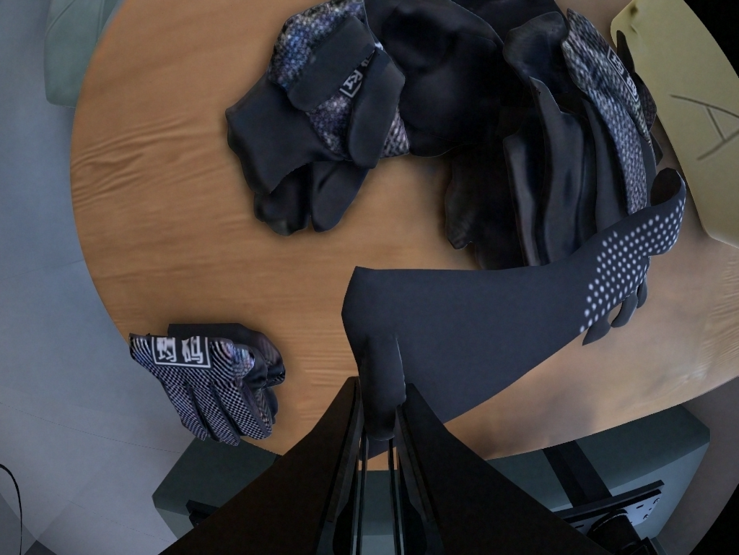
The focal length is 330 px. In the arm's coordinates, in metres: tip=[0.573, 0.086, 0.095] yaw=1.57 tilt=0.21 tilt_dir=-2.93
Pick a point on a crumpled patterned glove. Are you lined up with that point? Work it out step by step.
Crumpled patterned glove: pixel (311, 87)
Where the gripper would land: (382, 281)
Gap right in the picture ≈ -0.042 m
Gap up in the picture ≈ 0.132 m
Picture right, in the arm's axes = (cos(yaw), sin(yaw)) = (cos(1.57), sin(1.57)) = (0.001, 1.000)
Picture up, in the arm's axes = (-sin(yaw), cos(yaw)) = (-1.000, 0.001)
Move = gap right × picture right + gap up × picture up = -0.042 × (0.001, 1.000) + 0.132 × (-1.000, 0.001) = (-0.132, -0.042) m
Goal = tip + move = (0.573, 0.086) + (-0.132, -0.042) = (0.441, 0.044) m
Length of the move = √((-0.132)² + (-0.042)²) = 0.139 m
Lined up (within 0.02 m)? 0.139 ≥ 0.02, so no
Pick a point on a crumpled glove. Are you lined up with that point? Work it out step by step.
Crumpled glove: pixel (588, 57)
Where the gripper would land: (382, 281)
Gap right in the picture ≈ 0.126 m
Gap up in the picture ≈ 0.149 m
Picture right, in the arm's axes = (cos(yaw), sin(yaw)) = (cos(1.57), sin(1.57)) = (0.001, 1.000)
Picture up, in the arm's axes = (-sin(yaw), cos(yaw)) = (-1.000, 0.001)
Move = gap right × picture right + gap up × picture up = 0.126 × (0.001, 1.000) + 0.149 × (-1.000, 0.001) = (-0.149, 0.126) m
Goal = tip + move = (0.573, 0.086) + (-0.149, 0.126) = (0.424, 0.212) m
Length of the move = √((-0.149)² + 0.126²) = 0.195 m
Lined up (within 0.02 m)? 0.195 ≥ 0.02, so no
